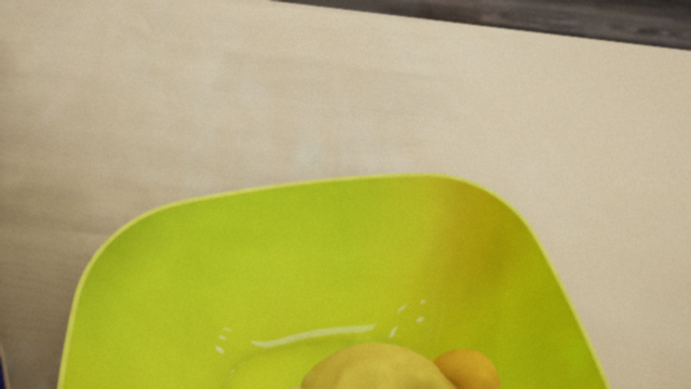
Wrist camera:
Prompt: Straight-line distance, the point at (380,41) to the point at (195,277)? Use inches. Digits only.
Response: 10.1

Prompt: Looking at this photo, what's the depth of the point at (352,286)? Use inches. Digits only.
Response: 11.7

Prompt: If I'm looking through this camera, how far away is the point at (614,136)? Use inches. Digits only.
Response: 15.9

Prompt: closest to cam between the point at (195,277) and the point at (621,217)?
Response: point at (195,277)

Prompt: The point at (380,41) and the point at (636,338): which of them is farther from the lens?
Response: point at (380,41)

Prompt: Less than 8 inches between the lens and the point at (424,27)? Reply YES or NO.
Response: NO

